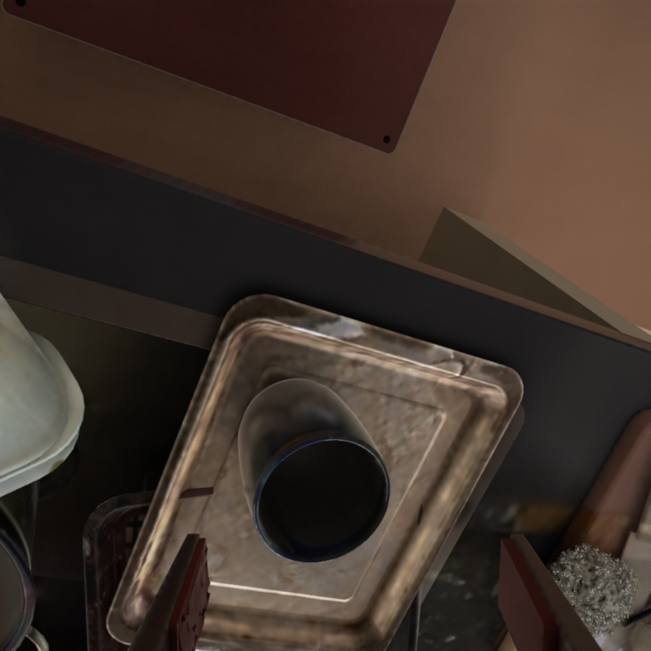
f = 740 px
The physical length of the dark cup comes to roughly 10.3 centimeters.
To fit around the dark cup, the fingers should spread 7.3 centimeters.
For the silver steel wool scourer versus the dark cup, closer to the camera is the dark cup.
